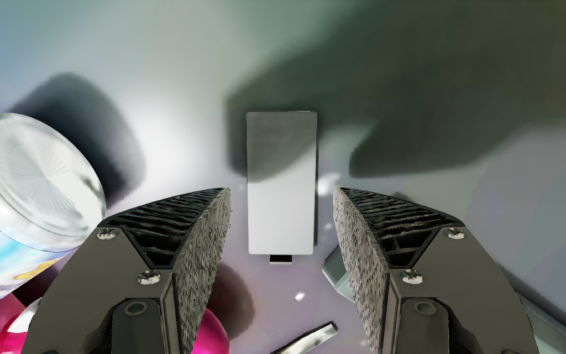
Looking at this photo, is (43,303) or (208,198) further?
(208,198)

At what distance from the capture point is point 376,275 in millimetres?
98

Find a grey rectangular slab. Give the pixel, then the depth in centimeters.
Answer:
[277, 233], 18.1 centimeters

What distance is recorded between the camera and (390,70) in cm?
16.2

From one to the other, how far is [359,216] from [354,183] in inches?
2.54

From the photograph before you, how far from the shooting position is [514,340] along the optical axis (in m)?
0.070

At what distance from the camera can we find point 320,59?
0.161 m

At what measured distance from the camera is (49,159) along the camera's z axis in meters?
0.157

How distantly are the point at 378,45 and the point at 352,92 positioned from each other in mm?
19

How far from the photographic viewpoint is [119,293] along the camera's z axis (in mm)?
83

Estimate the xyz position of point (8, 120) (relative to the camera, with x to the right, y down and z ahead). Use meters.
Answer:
(-0.094, -0.019, 0.146)

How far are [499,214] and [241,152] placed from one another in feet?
0.375

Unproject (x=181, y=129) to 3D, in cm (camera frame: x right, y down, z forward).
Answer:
(-4.1, -1.9, 17.1)

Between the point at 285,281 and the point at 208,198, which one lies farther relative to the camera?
the point at 285,281

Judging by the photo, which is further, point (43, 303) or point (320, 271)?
point (320, 271)

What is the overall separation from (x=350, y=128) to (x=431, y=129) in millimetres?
33

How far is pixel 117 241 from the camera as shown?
4.00 inches

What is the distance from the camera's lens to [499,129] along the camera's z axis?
0.558 feet
